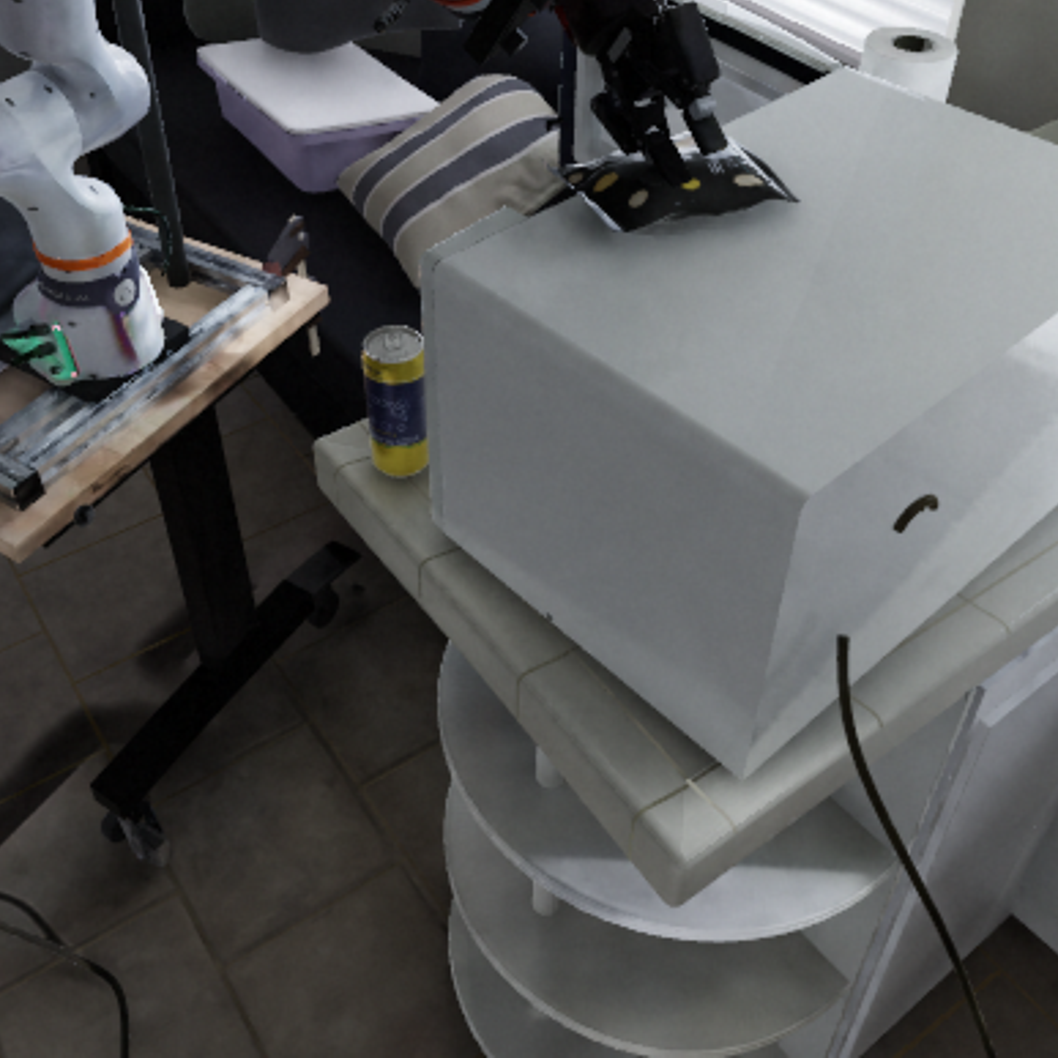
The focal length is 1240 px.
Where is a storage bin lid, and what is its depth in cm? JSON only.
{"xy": [315, 83], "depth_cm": 261.5}
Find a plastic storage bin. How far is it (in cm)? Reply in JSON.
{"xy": [323, 157], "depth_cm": 252.7}
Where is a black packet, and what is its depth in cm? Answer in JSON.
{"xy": [742, 184], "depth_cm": 98.1}
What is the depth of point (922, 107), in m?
1.136
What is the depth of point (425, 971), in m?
1.791
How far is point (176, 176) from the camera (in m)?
2.677
